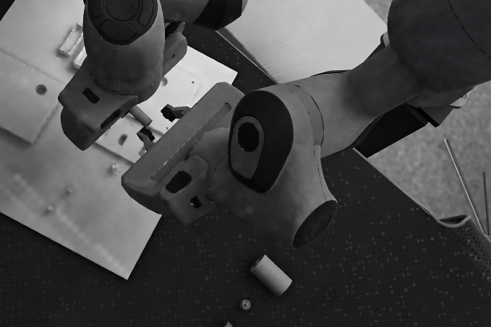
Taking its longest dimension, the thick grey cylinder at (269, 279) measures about 0.06 metres.
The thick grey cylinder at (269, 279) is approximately 0.03 metres in width.
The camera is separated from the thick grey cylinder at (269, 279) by 0.94 metres.
